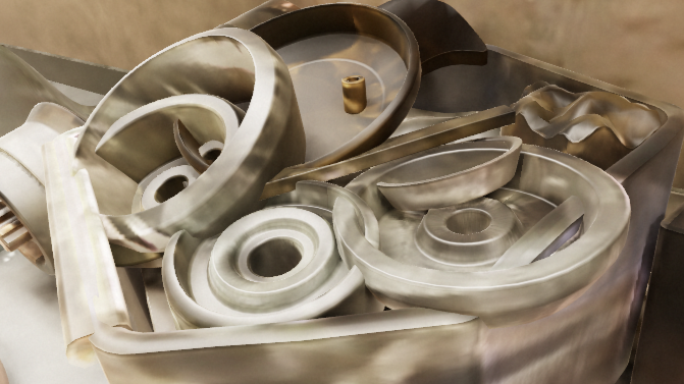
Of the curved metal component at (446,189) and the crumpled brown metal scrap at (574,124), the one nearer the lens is the curved metal component.
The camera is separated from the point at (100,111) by 23.8 cm.
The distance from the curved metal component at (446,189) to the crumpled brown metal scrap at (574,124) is 8.2 cm.
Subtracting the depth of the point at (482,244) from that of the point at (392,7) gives 14.3 cm.
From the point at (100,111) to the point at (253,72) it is 6.7 cm.
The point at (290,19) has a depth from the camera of 27.0 cm.
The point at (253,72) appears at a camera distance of 23.2 cm.
